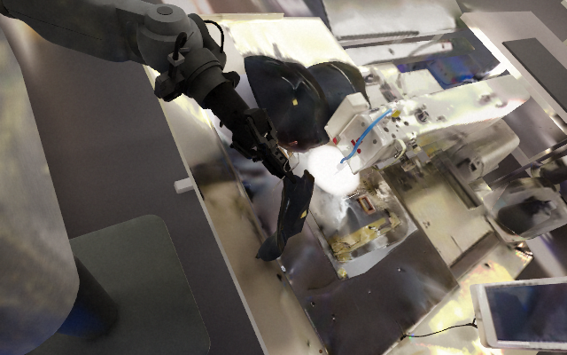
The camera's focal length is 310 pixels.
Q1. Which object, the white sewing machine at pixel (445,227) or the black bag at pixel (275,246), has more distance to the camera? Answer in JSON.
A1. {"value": "white sewing machine"}

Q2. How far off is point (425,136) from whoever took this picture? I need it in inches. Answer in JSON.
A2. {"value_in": 30.6}

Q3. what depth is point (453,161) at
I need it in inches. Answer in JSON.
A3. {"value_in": 45.4}

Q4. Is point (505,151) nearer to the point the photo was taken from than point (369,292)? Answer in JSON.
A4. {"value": false}

